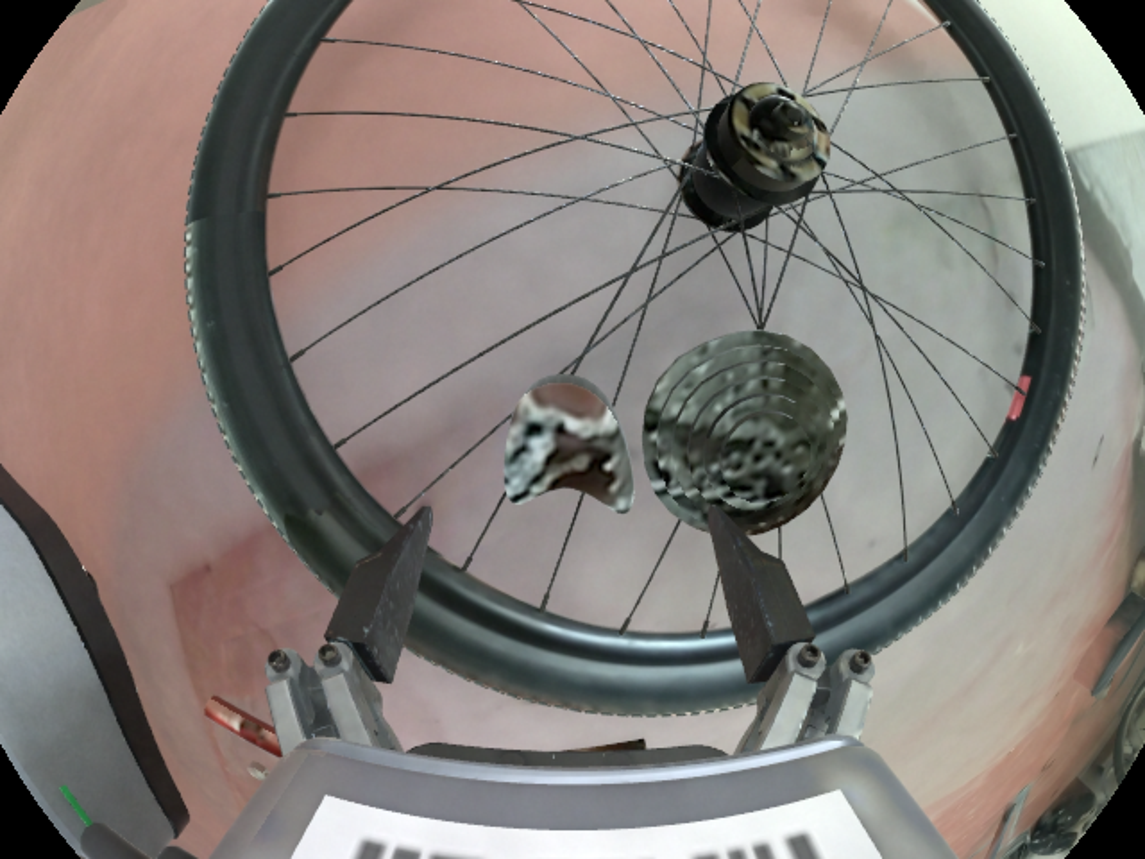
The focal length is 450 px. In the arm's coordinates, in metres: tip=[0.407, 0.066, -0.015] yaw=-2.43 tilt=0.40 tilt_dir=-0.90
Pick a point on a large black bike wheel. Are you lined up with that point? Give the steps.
Large black bike wheel: at (766, 163)
Where the gripper would land: (569, 461)
Gap right in the picture ≈ 0.088 m
Gap up in the picture ≈ 0.137 m
Picture right, in the arm's axes = (cos(yaw), sin(yaw)) = (cos(-2.43), sin(-2.43)) = (-0.757, -0.653)
Picture up, in the arm's axes = (-sin(yaw), cos(yaw)) = (0.653, -0.757)
Move = gap right × picture right + gap up × picture up = 0.088 × (-0.757, -0.653) + 0.137 × (0.653, -0.757) = (0.023, -0.161) m
Goal = tip + move = (0.407, 0.066) + (0.023, -0.161) = (0.430, -0.095) m
Length of the move = √(0.023² + (-0.161)²) = 0.163 m
Lined up (within 0.02 m)? 0.163 ≥ 0.02, so no
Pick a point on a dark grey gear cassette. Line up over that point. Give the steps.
Dark grey gear cassette: at (718, 396)
Where the gripper would land: (569, 461)
Gap right in the picture ≈ 0.070 m
Gap up in the picture ≈ 0.031 m
Picture right, in the arm's axes = (cos(yaw), sin(yaw)) = (cos(-2.43), sin(-2.43)) = (-0.757, -0.653)
Picture up, in the arm's axes = (-sin(yaw), cos(yaw)) = (0.653, -0.757)
Move = gap right × picture right + gap up × picture up = 0.070 × (-0.757, -0.653) + 0.031 × (0.653, -0.757) = (-0.033, -0.069) m
Goal = tip + move = (0.407, 0.066) + (-0.033, -0.069) = (0.374, -0.003) m
Length of the move = √((-0.033)² + (-0.069)²) = 0.076 m
Lined up before the move (within 0.02 m)? 0.076 ≥ 0.02, so no
